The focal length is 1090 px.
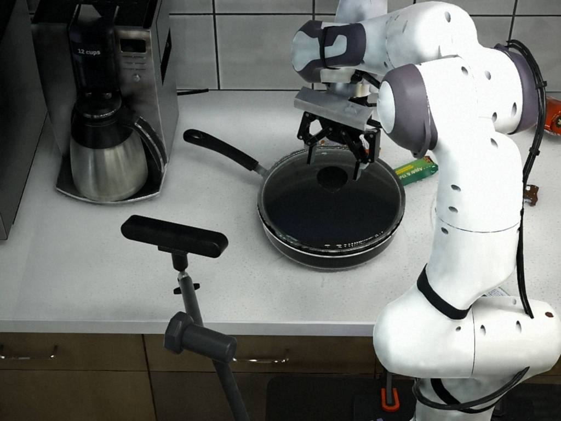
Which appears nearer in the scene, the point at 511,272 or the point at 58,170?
the point at 511,272

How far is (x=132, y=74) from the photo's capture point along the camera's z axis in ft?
6.55

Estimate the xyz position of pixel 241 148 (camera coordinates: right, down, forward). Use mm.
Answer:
(-80, -126, 2241)

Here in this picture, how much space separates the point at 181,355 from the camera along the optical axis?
2064mm

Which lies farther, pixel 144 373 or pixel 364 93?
pixel 144 373

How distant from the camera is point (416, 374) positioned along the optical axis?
1466 millimetres

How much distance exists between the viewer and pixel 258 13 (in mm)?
2217

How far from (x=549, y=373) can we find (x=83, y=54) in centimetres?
105.4

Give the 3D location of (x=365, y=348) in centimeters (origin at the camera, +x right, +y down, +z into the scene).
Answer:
(15.9, 25.7, 203.7)

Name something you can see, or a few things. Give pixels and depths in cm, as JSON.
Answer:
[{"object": "black frying pan", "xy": [316, 260], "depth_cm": 198.2}, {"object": "steel coffee carafe", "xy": [115, 144], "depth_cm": 203.8}]

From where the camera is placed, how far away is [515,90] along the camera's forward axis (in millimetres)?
1376

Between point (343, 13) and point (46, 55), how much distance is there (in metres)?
0.56

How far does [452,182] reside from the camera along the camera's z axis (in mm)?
1350

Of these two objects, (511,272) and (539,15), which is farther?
(539,15)

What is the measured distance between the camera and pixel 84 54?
6.376 ft

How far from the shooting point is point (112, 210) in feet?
6.97

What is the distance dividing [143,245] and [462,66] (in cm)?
87.7

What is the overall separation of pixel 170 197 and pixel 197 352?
0.70m
